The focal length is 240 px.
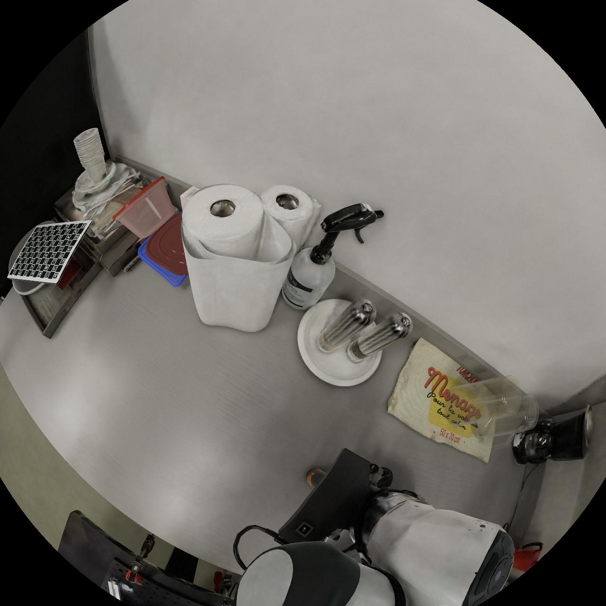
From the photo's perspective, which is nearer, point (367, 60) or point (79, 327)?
point (367, 60)

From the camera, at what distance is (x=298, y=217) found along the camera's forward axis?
0.370 m

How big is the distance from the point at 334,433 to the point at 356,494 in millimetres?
305

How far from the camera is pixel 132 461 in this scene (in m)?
0.350

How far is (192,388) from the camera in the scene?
465 mm

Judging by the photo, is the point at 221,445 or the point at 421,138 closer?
the point at 421,138

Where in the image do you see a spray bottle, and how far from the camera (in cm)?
(317,270), 48.5 cm

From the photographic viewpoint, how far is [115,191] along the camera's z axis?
1.671 feet

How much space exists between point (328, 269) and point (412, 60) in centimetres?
41.7

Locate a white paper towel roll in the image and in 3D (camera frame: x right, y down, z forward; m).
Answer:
[236,302], at (-0.123, -0.001, 0.430)

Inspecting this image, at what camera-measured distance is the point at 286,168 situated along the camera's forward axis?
43.0cm

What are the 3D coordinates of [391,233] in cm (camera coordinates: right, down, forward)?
(17.6, -13.9, 44.2)

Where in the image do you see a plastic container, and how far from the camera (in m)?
(141, 218), 0.442 m

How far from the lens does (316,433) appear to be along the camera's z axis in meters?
0.489

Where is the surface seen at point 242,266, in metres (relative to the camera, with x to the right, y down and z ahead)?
(-0.086, -0.052, 0.331)

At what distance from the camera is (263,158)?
43.0 cm

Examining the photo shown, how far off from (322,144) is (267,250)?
217 mm

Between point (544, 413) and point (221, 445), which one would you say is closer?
point (221, 445)

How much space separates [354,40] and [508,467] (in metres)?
1.305

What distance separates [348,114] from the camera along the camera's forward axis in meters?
0.293
